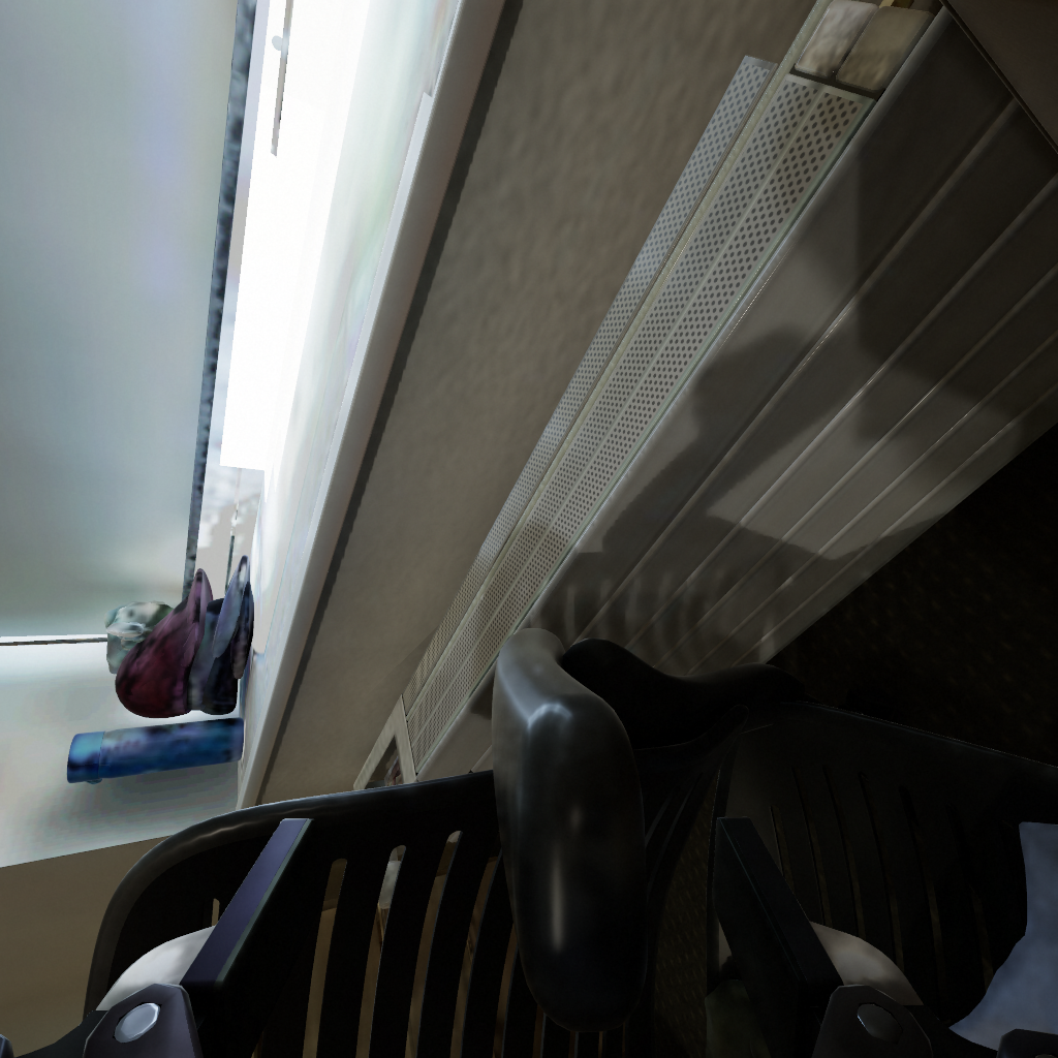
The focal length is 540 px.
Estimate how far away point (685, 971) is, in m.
1.038
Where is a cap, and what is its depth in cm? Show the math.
Pixel: (219, 639)
Opposite edges: (199, 710), (234, 570)
Size in pixels = sqrt((234 - 199)^2 + (710 - 570)^2) = 144 px
Physical size: about 22.4 cm
Depth = focal length * physical size / size in pixels = 540 * 22.4 / 144 = 84.0 cm
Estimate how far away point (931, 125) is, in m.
0.260
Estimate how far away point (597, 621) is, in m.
0.519
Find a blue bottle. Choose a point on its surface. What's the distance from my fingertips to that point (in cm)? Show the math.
Where the fingertips would meet: pixel (518, 817), depth: about 13.2 cm
Blue bottle: pixel (103, 746), depth: about 79.6 cm
Ahead = object depth - fingertip depth = 79.6 - 13.2 = 66.4 cm
Right of the fingertips: about -62.1 cm
Down from the fingertips: about 24.9 cm
Straight-line distance = sqrt(ahead^2 + right^2 + down^2) = sqrt(66.4^2 + (-62.1)^2 + 24.9^2) = 94.3 cm
